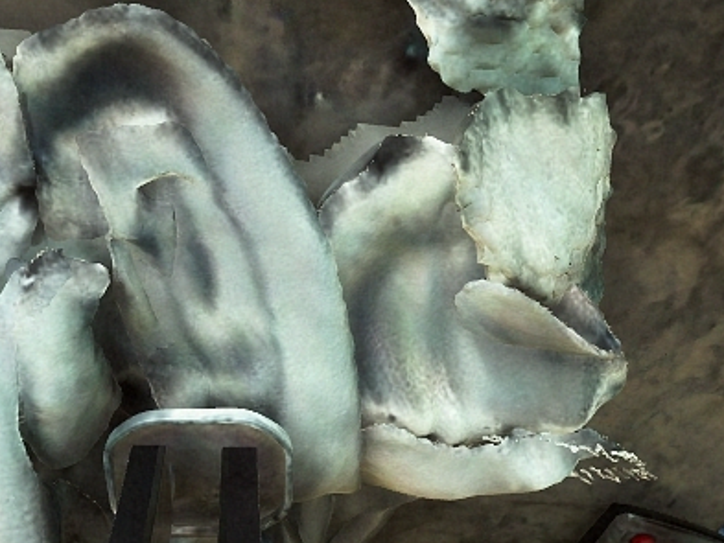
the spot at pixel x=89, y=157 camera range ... 4.4 in
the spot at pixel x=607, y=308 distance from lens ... 8.2 in
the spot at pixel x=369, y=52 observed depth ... 6.1 in
